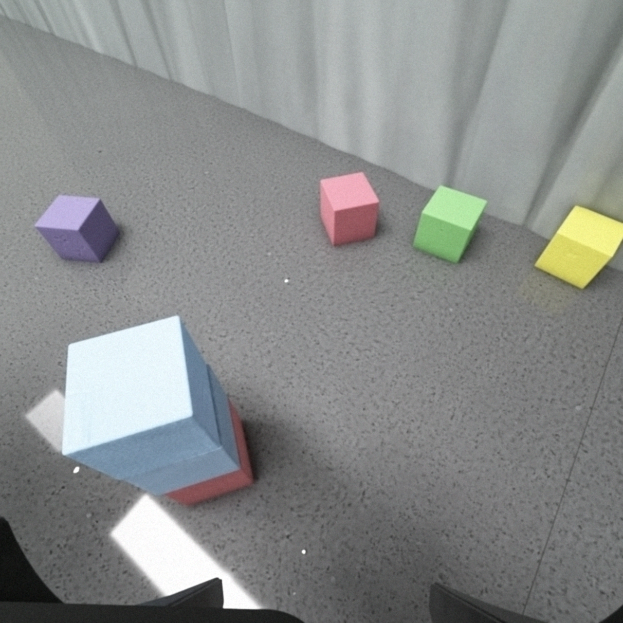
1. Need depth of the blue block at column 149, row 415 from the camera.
approx. 16.7 cm
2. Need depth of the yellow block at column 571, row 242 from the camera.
approx. 38.0 cm
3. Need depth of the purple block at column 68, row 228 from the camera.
approx. 40.4 cm
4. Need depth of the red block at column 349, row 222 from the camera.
approx. 42.6 cm
